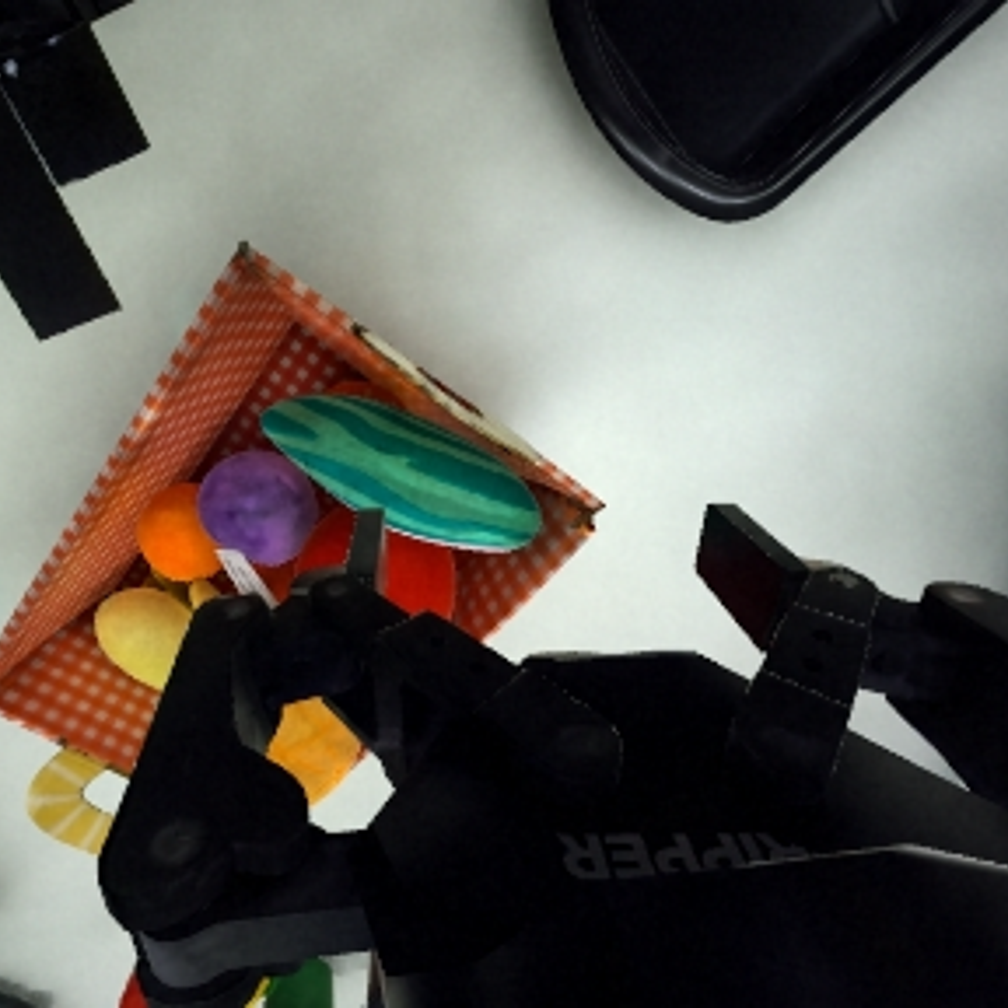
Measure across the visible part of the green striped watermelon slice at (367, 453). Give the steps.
Physical span ≈ 12.8 cm
Opposite edges: (273, 406), (535, 537)
Apparent span = √((535 - 273)² + (537 - 406)²) = 293 px
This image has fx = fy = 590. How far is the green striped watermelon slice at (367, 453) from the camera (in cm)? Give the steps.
Depth = focal length × physical span / apparent span = 590 × 12.8 / 293 = 25.8 cm
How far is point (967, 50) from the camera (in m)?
0.273
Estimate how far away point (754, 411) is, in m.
0.343
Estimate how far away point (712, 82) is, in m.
0.274
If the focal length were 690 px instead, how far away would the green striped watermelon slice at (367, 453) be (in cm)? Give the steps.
Depth = focal length × physical span / apparent span = 690 × 12.8 / 293 = 30.1 cm
